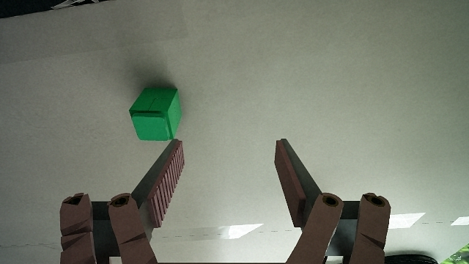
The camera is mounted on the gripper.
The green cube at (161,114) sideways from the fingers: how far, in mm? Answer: left 56 mm
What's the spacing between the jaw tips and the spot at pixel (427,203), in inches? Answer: 14.5 in
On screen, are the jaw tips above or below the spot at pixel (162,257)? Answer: above
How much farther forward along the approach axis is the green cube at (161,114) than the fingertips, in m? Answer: 0.026 m
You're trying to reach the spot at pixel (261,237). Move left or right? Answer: right
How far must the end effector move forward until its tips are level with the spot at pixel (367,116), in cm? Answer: 7.0 cm
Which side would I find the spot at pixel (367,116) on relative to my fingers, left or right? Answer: right
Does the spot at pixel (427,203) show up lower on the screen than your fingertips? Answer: yes
